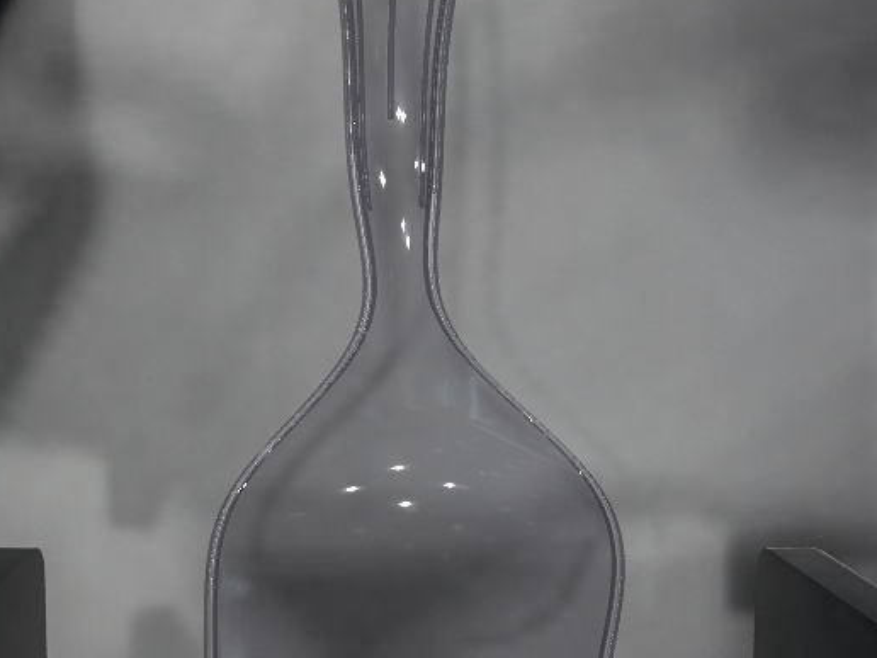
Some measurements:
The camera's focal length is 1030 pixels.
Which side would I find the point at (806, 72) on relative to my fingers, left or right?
right
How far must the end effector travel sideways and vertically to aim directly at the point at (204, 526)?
left: 0.027 m, up: 0.002 m
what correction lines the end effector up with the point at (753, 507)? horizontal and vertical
right: 0.050 m, up: 0.010 m
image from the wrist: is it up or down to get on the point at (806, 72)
up
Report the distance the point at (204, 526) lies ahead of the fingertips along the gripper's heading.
about 0.023 m
